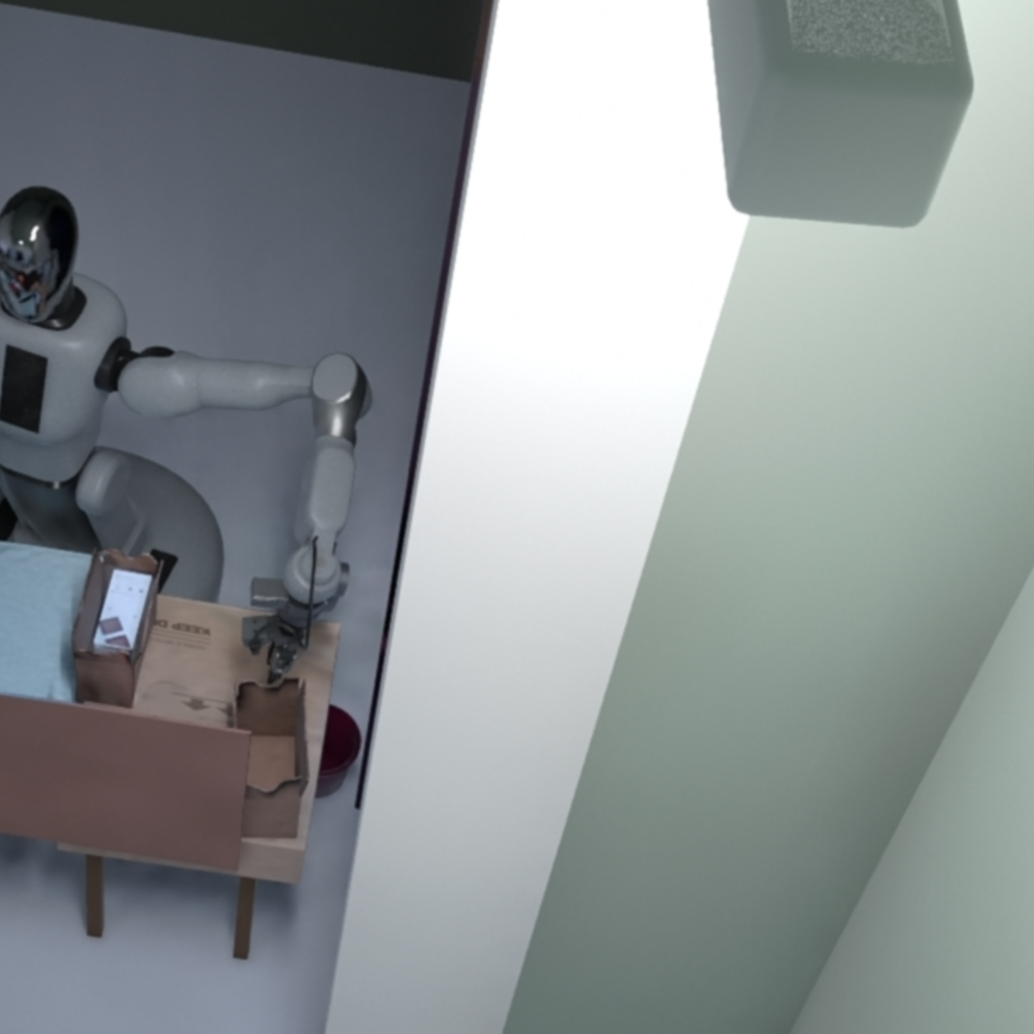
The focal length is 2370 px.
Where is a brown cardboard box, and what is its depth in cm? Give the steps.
Position in the image: (112, 674)
Endpoints: (93, 702), (131, 557)
Apparent size = sqrt((131 - 93)**2 + (702 - 557)**2) = 150 px
Physical size ~ 27.3 cm
Depth = focal length * physical size / apparent size = 2370 * 27.3 / 150 = 431.3 cm
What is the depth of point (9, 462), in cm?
435.3
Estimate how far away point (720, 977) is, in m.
3.596
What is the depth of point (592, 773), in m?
3.180
